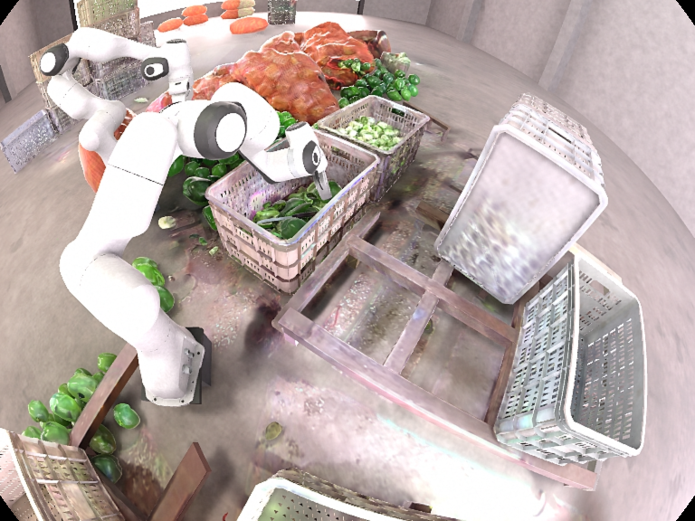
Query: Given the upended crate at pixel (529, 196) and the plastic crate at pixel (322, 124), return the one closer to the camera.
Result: The upended crate at pixel (529, 196) and the plastic crate at pixel (322, 124) differ in depth, and the closer of them is the upended crate.
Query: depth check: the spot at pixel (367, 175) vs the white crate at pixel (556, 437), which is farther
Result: Between the white crate at pixel (556, 437) and the spot at pixel (367, 175), the one that lies farther from the camera is the spot at pixel (367, 175).
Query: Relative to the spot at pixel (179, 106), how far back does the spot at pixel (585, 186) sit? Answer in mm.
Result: Relative to the camera, the spot at pixel (585, 186) is deeper than the spot at pixel (179, 106) by 95 millimeters.
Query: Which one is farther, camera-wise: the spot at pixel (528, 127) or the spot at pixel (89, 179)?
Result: In this photo, of the spot at pixel (528, 127) and the spot at pixel (89, 179), the more distant one is the spot at pixel (89, 179).
